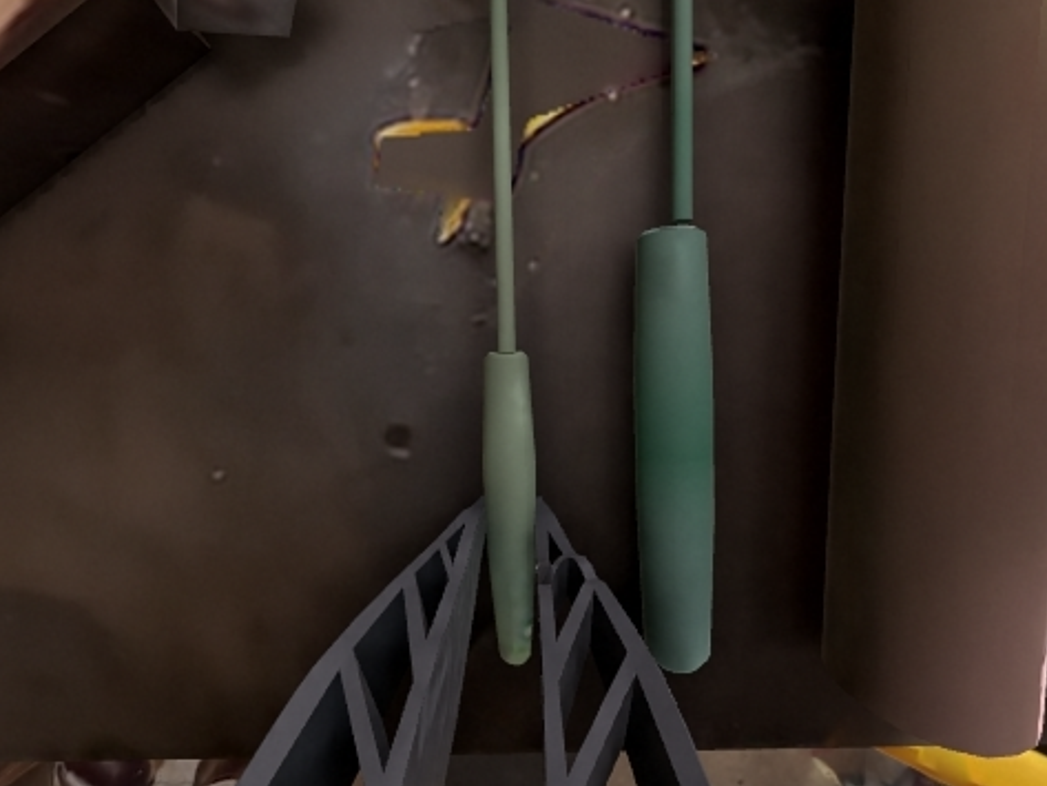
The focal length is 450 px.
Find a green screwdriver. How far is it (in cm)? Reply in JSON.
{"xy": [662, 408], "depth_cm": 8.7}
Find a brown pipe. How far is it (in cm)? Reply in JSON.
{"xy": [1001, 160], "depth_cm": 6.8}
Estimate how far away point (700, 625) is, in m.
0.091
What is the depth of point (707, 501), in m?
0.090
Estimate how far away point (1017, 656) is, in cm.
7.1
